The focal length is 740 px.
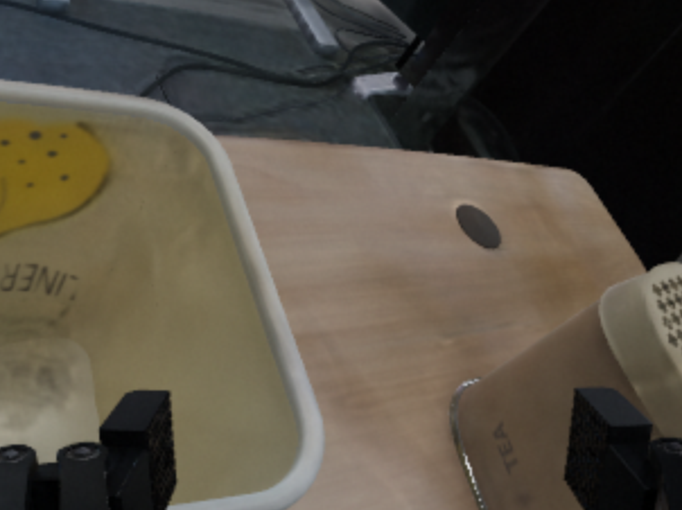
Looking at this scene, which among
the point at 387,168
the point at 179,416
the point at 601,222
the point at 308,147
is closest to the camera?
the point at 179,416

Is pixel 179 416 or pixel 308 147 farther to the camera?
pixel 308 147

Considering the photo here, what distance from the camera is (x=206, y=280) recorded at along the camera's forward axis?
0.259 m

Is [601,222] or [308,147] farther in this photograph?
[601,222]

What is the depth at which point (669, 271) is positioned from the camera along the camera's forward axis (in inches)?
15.76

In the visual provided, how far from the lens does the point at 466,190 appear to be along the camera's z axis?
647mm

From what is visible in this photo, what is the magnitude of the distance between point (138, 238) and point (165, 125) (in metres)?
0.052

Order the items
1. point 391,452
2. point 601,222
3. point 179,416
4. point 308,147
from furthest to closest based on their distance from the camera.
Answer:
point 601,222 → point 308,147 → point 391,452 → point 179,416

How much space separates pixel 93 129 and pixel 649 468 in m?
0.222

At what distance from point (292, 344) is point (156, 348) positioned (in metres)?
0.082

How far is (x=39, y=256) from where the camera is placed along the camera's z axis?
295mm

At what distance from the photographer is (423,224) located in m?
0.578

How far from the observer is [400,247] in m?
0.545

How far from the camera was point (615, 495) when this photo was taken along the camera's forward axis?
4.09 inches

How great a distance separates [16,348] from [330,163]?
307 mm

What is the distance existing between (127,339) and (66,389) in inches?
1.64

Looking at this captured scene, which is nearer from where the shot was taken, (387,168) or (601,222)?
(387,168)

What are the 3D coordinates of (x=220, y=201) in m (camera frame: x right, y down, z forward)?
(-0.042, -0.019, 0.260)

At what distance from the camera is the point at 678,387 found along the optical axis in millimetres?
338

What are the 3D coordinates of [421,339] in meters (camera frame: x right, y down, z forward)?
(0.054, 0.056, 0.493)

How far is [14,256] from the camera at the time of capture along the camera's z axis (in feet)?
0.936

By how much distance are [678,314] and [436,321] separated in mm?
182

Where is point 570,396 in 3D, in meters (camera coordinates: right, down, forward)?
(0.125, 0.075, 0.385)
